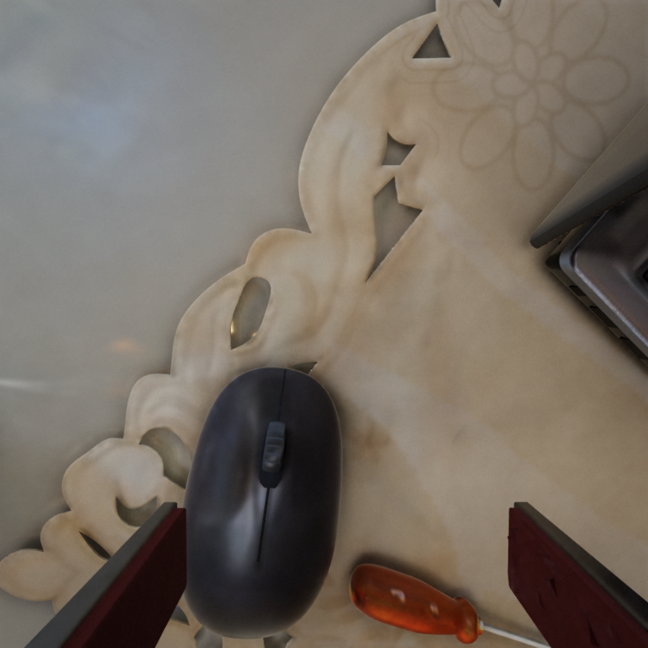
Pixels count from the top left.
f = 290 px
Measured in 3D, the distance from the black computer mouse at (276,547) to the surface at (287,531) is 0.2 in.
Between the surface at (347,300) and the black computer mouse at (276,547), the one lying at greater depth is the surface at (347,300).
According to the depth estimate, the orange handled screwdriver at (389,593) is 5.2 in from the camera.
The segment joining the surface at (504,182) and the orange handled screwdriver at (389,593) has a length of 7.6 in.
